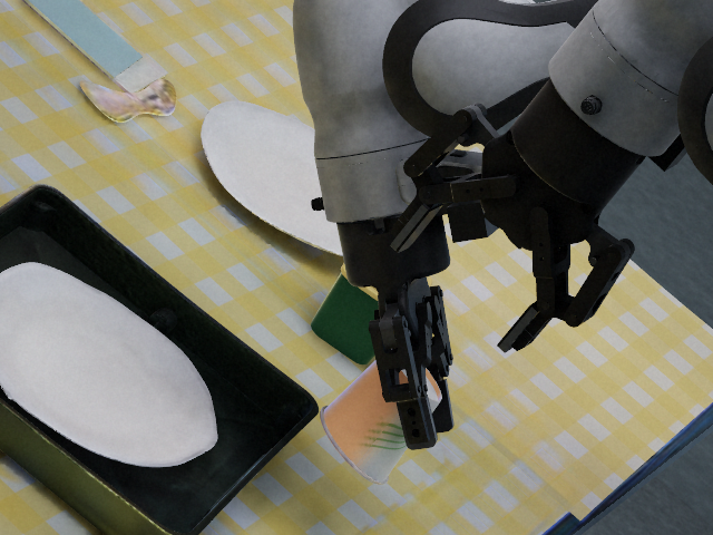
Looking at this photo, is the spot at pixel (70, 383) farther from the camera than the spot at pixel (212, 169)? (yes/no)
No.
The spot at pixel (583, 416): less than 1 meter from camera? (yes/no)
No.
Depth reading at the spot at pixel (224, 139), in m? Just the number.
2.46
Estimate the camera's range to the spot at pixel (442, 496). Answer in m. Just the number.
2.23
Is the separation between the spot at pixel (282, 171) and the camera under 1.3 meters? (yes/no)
No.
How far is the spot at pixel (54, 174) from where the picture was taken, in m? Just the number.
2.27
